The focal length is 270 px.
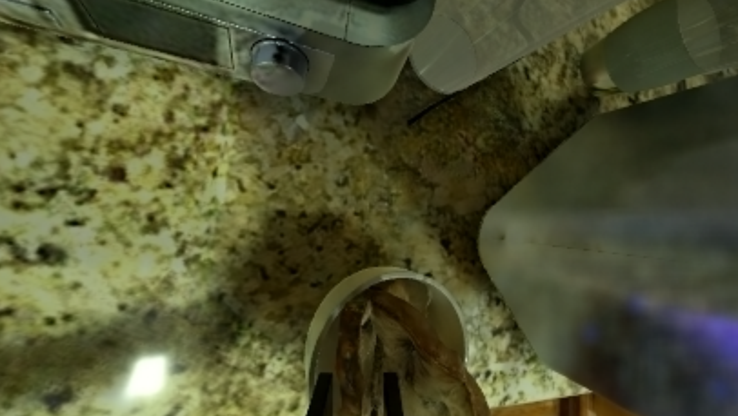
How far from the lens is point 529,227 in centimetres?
20.4

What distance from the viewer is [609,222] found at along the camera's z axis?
6.27 inches

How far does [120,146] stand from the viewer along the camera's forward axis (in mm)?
170

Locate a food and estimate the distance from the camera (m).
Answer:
[357, 335], 0.130 m

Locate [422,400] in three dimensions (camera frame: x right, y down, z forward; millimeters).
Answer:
(29, 101, 152)

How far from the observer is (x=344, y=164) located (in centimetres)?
22.2

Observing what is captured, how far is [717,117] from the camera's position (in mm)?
182

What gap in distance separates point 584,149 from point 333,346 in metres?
0.28

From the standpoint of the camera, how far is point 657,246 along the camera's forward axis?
0.14 m

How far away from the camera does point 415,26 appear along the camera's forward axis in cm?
15.7

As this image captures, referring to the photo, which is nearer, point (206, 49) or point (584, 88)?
point (206, 49)

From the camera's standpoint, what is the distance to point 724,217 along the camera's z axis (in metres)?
0.12

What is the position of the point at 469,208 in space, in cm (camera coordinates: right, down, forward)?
(9.9, -0.2, 26.6)

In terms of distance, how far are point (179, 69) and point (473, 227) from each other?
0.891 ft

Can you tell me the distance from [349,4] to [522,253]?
0.661 feet

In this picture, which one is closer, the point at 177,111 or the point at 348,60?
the point at 348,60

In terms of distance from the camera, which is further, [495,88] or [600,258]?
[495,88]

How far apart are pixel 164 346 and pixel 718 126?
38.4 cm
